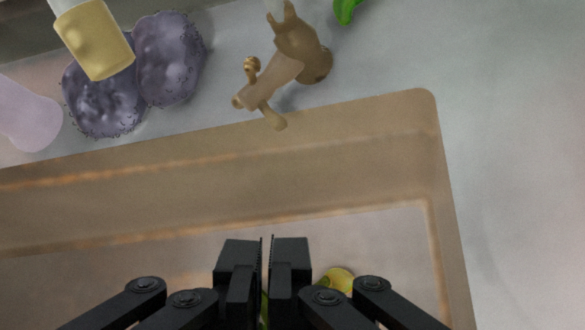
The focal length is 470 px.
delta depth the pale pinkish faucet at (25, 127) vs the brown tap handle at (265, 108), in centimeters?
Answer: about 6.7 centimeters
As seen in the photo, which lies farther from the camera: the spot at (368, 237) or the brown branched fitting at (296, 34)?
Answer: the spot at (368, 237)
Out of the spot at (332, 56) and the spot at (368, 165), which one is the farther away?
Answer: the spot at (368, 165)
